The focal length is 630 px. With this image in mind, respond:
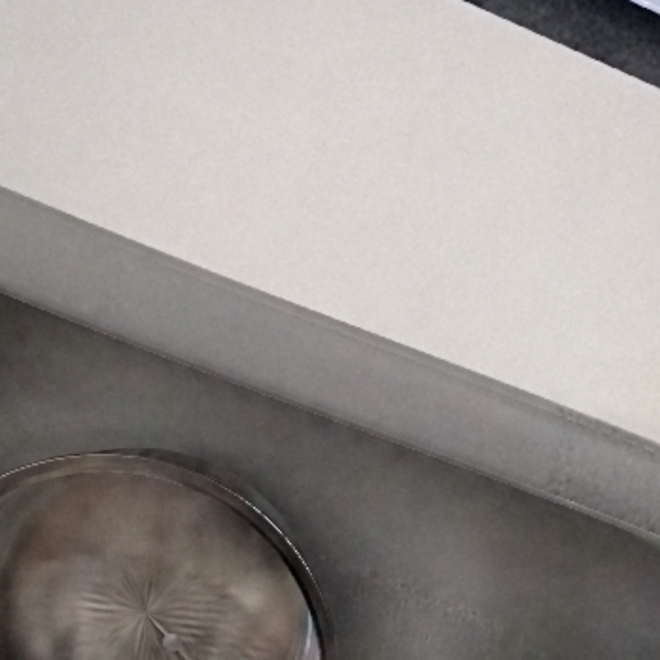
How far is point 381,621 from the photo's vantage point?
6.36 inches

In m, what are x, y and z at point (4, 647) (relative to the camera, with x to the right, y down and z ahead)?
(-0.084, 0.082, 0.159)

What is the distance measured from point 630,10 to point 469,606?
0.811 meters

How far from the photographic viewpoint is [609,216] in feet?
0.299

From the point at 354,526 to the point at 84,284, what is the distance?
0.102 m

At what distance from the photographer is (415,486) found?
15.9 cm

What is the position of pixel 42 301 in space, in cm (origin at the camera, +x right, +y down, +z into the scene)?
(-3.9, -0.4, 8.6)

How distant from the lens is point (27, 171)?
0.293ft

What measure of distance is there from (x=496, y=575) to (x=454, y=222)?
110 mm

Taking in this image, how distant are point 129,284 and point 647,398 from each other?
2.99 inches

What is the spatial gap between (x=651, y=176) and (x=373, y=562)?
4.46 inches

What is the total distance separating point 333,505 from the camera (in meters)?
0.160

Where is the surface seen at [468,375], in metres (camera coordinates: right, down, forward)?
(0.020, 0.007, 0.089)

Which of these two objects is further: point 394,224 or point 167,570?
point 167,570

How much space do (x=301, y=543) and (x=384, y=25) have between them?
121mm

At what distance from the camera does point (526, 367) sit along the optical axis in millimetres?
92

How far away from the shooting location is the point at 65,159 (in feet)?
0.293

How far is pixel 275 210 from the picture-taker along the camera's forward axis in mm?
90

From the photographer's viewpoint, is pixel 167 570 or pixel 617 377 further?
pixel 167 570

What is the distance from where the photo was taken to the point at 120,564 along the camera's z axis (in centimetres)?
15.9
